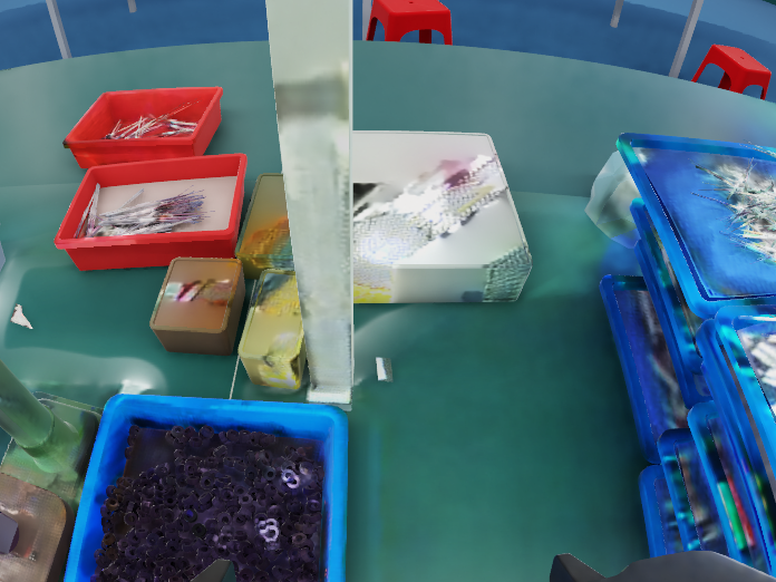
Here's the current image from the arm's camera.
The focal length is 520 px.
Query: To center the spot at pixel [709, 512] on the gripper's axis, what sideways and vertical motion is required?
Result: right: 256 millimetres; down: 127 millimetres
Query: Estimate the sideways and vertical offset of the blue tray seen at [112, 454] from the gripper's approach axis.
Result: left: 221 millimetres; down: 108 millimetres
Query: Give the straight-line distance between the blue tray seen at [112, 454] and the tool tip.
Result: 348 millimetres
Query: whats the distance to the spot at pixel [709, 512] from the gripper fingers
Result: 331 millimetres
